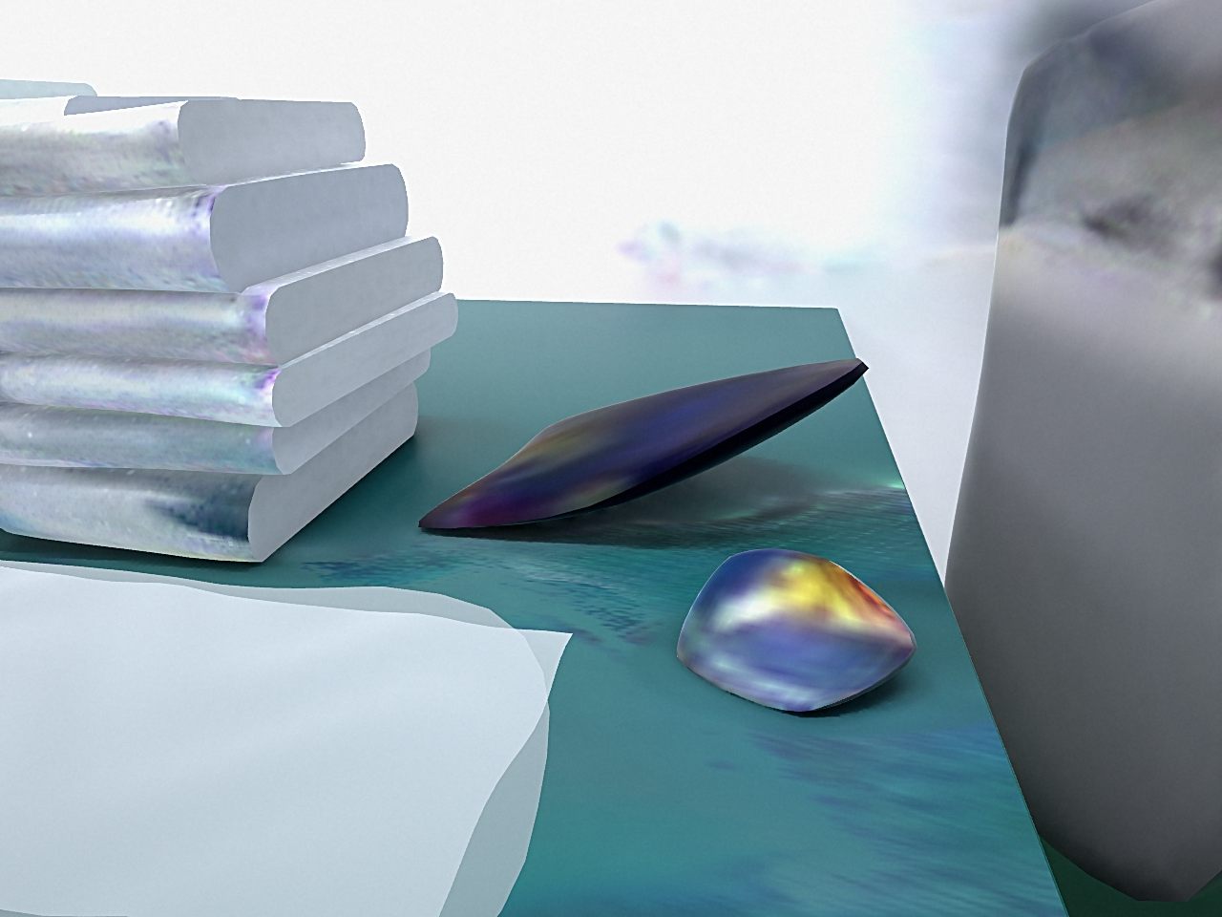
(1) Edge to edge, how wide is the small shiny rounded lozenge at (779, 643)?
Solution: 11.1 cm
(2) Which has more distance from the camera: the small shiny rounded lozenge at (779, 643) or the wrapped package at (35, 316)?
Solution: the wrapped package
